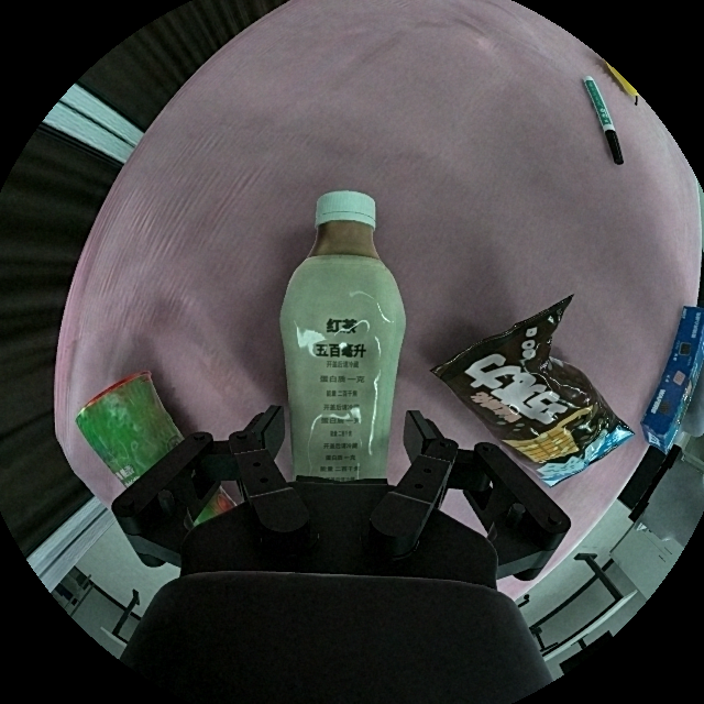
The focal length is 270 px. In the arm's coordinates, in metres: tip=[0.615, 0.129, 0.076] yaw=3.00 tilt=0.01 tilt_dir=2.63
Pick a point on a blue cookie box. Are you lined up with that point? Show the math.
Blue cookie box: at (645, 422)
Spot straight below the gripper: (344, 408)
Gap right in the image ≈ 0.383 m
Gap up in the image ≈ -0.041 m
Image right, in the arm's axes = (cos(yaw), sin(yaw)) = (cos(3.00), sin(3.00)) = (-0.990, 0.141)
Image up, in the arm's axes = (-sin(yaw), cos(yaw)) = (-0.141, -0.990)
Move = gap right * image right + gap up * image up = 0.383 * (-0.990, 0.141) + (-0.041) * (-0.141, -0.990) = (-0.373, 0.095) m
New position = tip + move = (0.615, 0.129) + (-0.373, 0.095) = (0.242, 0.224) m
Length of the move = sqrt((-0.373)^2 + 0.095^2) = 0.385 m
Lined up (within 0.02 m)? 0.385 >= 0.02, so no
